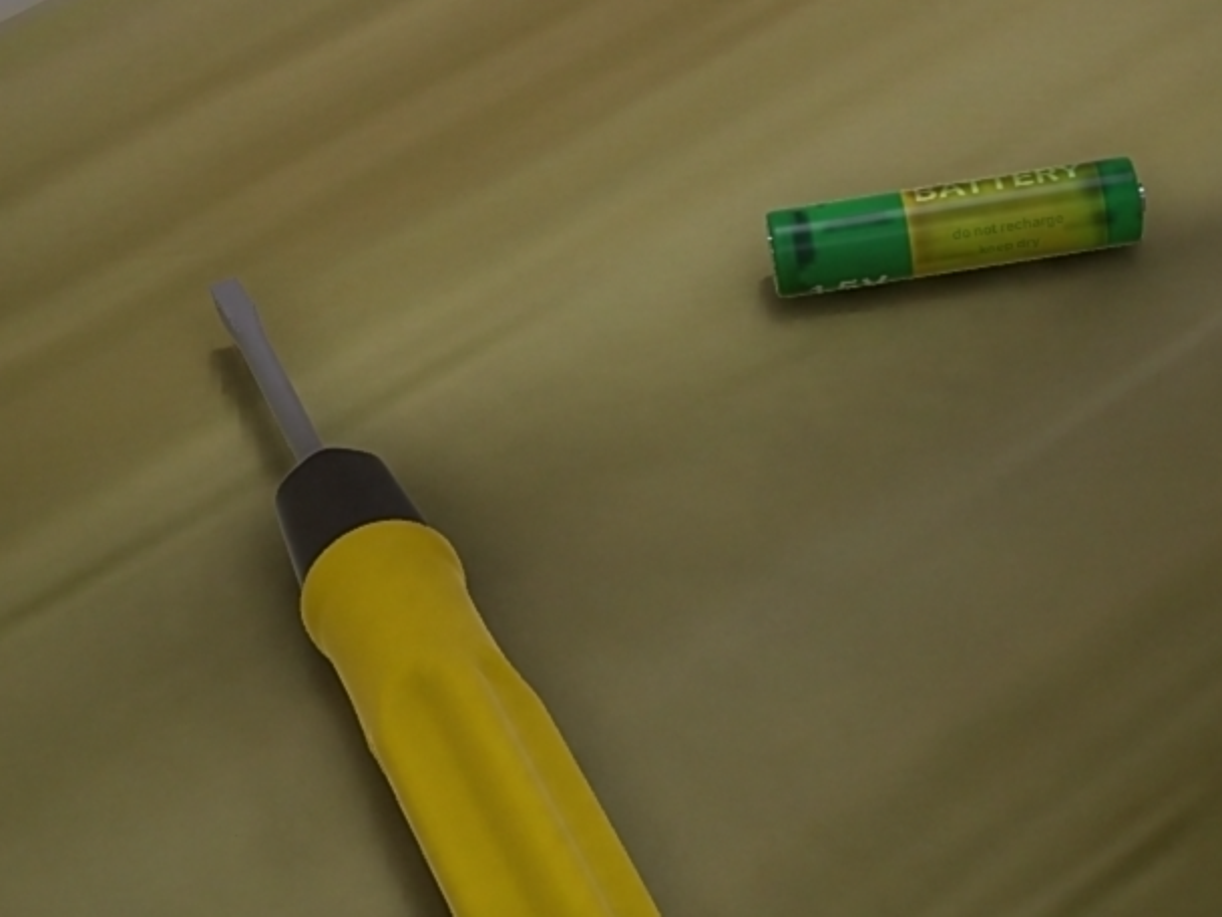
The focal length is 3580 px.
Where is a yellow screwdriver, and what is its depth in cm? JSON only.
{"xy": [386, 630], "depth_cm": 35.7}
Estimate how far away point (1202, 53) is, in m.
0.457
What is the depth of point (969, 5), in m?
0.474
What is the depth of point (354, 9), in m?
0.492
